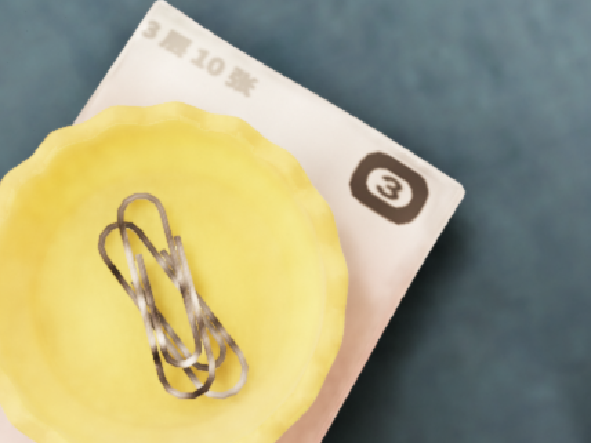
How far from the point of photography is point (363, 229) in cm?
17.0

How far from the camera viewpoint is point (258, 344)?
0.537 feet

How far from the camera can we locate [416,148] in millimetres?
199

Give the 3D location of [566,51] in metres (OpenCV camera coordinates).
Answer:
(0.044, -0.028, 0.202)

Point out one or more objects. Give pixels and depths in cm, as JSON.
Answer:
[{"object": "paper clips", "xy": [182, 291], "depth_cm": 16.1}]

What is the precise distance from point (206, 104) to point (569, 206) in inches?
2.52

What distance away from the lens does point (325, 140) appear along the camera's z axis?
0.563ft

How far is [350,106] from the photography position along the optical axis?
199 millimetres

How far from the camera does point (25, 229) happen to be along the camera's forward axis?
0.516 feet

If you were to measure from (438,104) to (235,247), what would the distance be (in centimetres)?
5.1

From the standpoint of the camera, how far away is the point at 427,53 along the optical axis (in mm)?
201

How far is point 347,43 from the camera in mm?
201

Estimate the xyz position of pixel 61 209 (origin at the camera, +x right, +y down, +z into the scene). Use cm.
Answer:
(-3.1, -0.2, 16.1)
